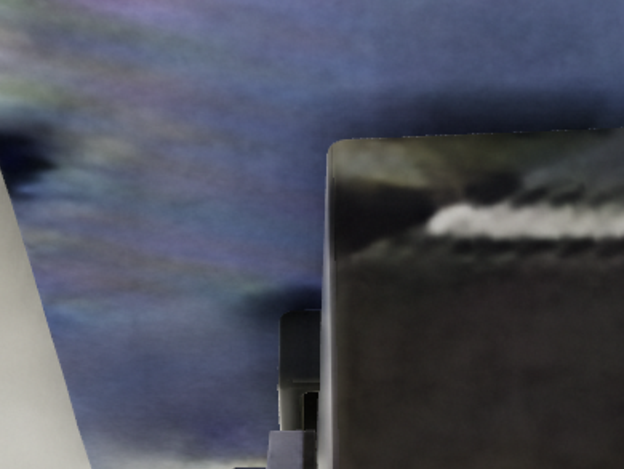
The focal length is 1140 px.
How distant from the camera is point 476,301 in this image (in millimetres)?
154

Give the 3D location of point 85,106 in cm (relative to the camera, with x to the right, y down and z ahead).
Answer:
(-3.6, -2.0, 18.1)

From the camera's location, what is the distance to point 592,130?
0.172 meters

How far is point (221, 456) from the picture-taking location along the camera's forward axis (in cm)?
28.1

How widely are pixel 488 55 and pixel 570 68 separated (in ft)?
0.043

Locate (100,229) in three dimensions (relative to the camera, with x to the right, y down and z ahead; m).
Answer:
(-0.038, -0.001, 0.207)

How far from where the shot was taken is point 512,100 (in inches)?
7.10

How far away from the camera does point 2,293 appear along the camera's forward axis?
0.233 meters

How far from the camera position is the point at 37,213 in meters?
0.203

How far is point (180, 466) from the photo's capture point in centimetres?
28.6

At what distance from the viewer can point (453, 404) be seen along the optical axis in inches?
5.67

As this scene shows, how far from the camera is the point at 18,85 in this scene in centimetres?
17.7

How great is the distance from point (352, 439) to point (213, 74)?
6.4 centimetres

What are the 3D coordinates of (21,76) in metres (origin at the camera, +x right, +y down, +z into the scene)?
(-0.044, -0.024, 0.176)
